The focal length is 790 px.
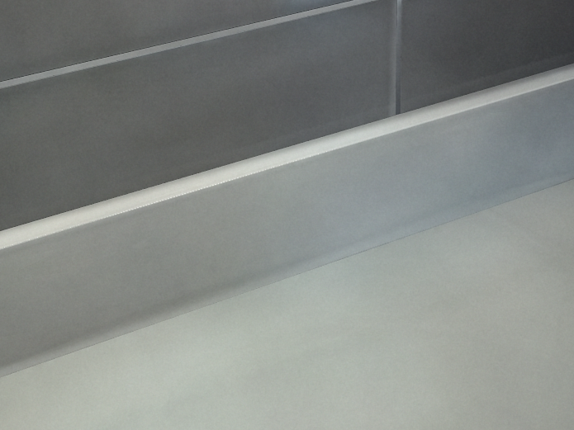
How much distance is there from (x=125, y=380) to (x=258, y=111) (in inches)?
8.44

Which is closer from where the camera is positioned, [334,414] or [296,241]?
[334,414]

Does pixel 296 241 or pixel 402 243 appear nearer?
pixel 296 241

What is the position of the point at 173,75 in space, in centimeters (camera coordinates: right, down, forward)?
(-7.6, -9.3, 53.7)

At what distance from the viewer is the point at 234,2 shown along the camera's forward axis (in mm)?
530

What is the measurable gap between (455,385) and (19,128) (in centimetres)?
33.0

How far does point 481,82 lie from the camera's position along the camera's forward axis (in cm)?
66.3

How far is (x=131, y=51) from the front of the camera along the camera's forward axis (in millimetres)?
516

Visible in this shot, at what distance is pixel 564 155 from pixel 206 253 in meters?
0.34

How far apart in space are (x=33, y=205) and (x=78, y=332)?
0.10m

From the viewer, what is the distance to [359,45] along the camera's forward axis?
0.59 meters

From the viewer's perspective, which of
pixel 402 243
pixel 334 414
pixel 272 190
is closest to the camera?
pixel 334 414

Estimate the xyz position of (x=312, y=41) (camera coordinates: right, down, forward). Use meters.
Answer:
(0.018, -0.123, 0.571)

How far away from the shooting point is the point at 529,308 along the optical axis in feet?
1.93

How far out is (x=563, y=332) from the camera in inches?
22.21

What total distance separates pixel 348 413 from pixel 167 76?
0.25 m

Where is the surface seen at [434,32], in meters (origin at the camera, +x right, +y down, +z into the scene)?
(0.113, -0.140, 0.616)

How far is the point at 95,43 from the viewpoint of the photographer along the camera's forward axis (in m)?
0.50

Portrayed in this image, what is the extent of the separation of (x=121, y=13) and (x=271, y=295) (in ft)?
0.79

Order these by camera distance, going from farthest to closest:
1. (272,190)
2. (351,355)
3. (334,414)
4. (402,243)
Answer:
(402,243)
(272,190)
(351,355)
(334,414)

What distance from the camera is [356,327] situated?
58.2 centimetres

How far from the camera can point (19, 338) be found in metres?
0.55

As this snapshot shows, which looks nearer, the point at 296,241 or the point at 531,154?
the point at 296,241
